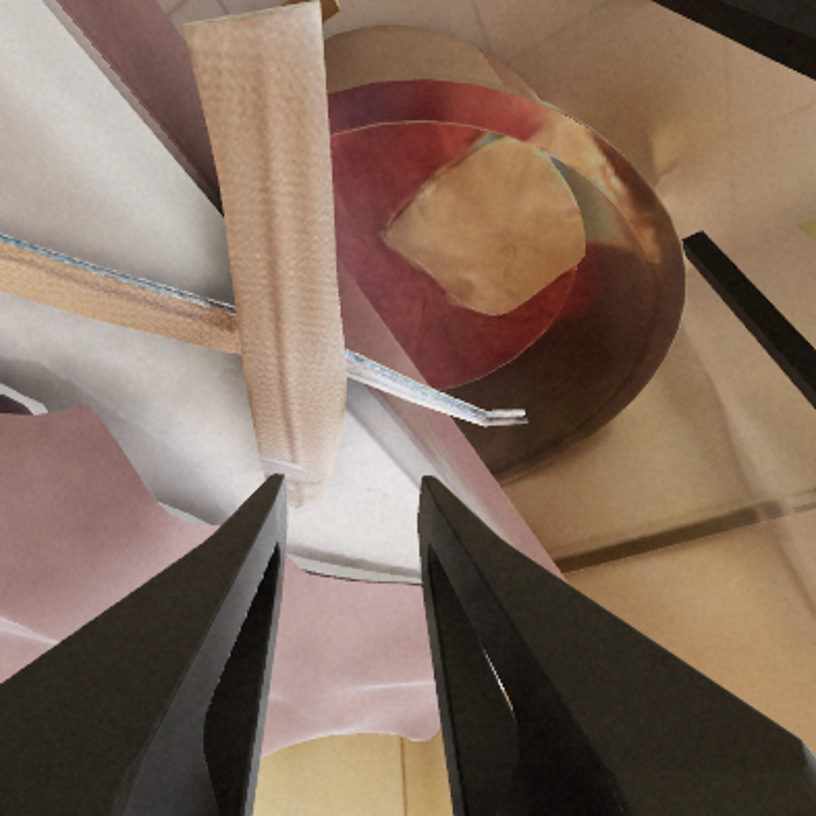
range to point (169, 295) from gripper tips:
58mm.
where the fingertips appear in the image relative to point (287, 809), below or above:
Above.
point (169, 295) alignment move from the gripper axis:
Left 36mm, up 44mm.
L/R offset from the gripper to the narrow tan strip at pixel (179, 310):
Left 35mm.
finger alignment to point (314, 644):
Left 14mm, down 102mm.
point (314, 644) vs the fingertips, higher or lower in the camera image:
Lower.
